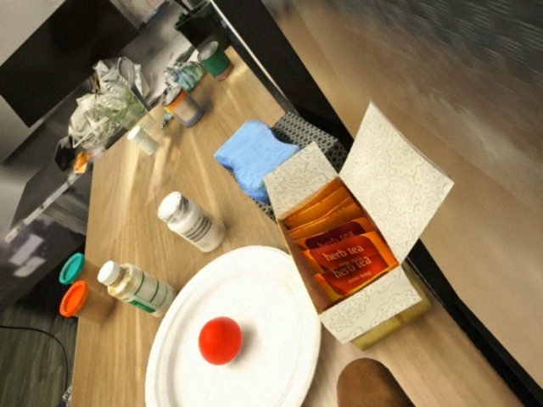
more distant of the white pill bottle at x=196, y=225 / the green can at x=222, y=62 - The green can
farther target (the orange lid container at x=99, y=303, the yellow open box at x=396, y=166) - The orange lid container
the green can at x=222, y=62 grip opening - 4.9 cm
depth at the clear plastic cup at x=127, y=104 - 80.8 cm
